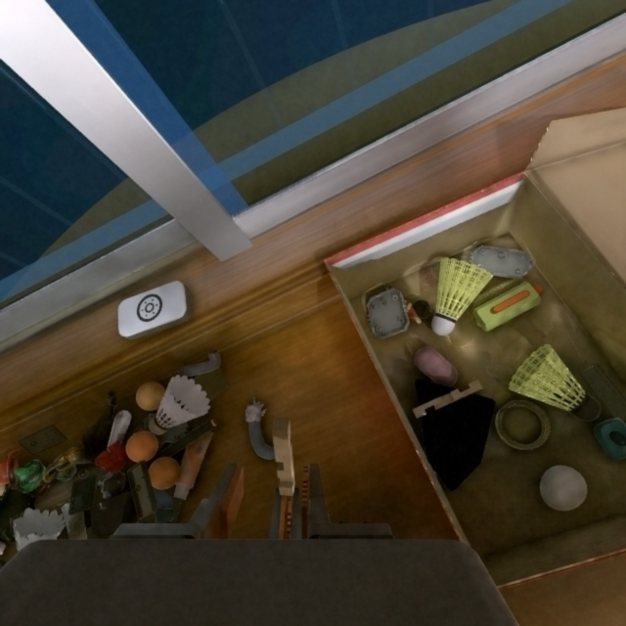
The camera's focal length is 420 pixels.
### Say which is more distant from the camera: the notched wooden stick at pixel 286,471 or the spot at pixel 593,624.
The spot at pixel 593,624, it's more distant.

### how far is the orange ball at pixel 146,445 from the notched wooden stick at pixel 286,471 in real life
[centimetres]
My estimate is 32.9 cm.

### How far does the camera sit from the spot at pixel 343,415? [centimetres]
About 50.2 cm from the camera.

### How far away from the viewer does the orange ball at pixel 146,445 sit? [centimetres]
Around 52.2 cm.

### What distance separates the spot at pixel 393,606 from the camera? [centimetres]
9.7 cm.

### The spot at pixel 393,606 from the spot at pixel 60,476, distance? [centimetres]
Best guess: 60.3 cm.

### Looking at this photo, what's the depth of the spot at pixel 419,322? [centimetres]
49.9 cm, roughly.

